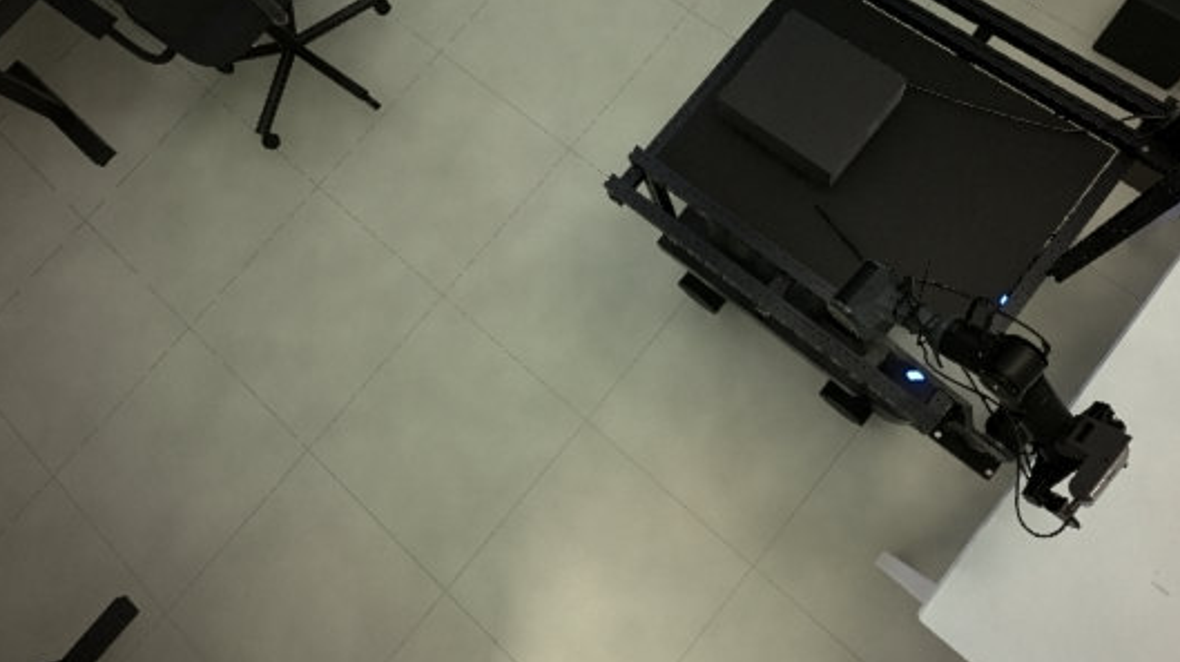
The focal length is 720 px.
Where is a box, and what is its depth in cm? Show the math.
Pixel: (801, 110)
Opposite edges: (751, 55), (870, 135)
Size in pixels = √((870 - 751)² + (135 - 55)²) = 143 px
Actual size ≈ 26.8 cm
Distance = focal length × actual size / size in pixels = 720 × 26.8 / 143 = 134.9 cm
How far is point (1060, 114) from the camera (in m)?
1.317
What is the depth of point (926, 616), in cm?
114.5
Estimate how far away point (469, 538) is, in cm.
201.9
